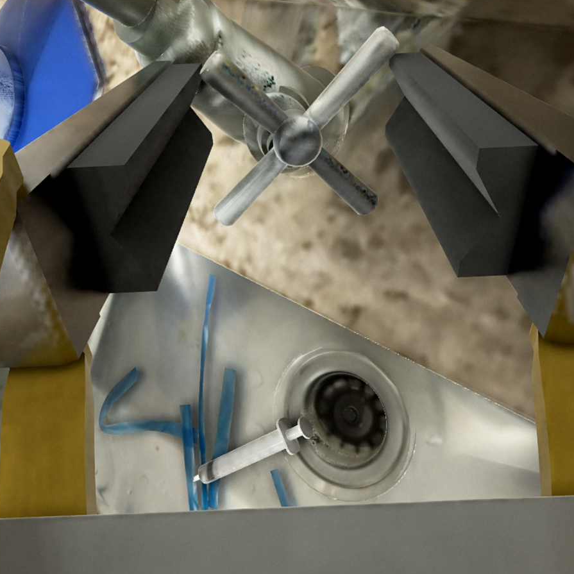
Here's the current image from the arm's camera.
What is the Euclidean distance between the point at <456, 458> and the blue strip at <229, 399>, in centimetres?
Close to 18 centimetres.
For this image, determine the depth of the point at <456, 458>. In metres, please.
About 0.31 metres.
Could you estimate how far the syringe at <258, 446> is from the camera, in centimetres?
I'd estimate 37 centimetres.
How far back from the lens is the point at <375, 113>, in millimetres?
That's 168 millimetres.
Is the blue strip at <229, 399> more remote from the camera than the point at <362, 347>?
yes
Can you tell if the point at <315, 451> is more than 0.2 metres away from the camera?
yes
